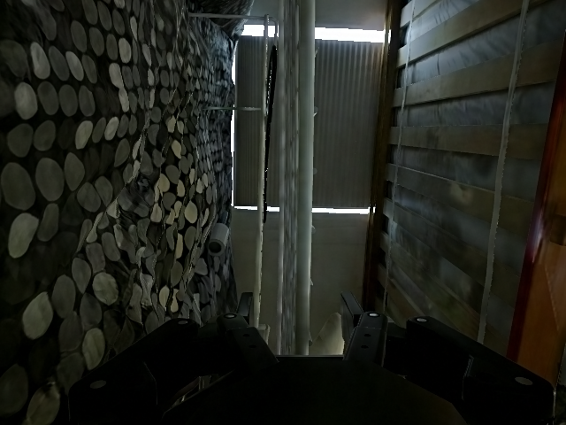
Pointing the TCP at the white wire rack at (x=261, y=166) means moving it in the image up.
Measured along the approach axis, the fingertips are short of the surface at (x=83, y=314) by 8.8 centimeters.
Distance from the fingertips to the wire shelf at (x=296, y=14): 18.3 centimeters.
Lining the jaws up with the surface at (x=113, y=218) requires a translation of 18.4 centimeters to the left and 3.0 centimeters up.
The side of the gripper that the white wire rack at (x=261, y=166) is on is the left.
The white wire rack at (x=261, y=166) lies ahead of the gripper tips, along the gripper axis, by 31.1 centimeters.
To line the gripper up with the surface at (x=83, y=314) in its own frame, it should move 16.9 centimeters to the left and 3.7 centimeters down.
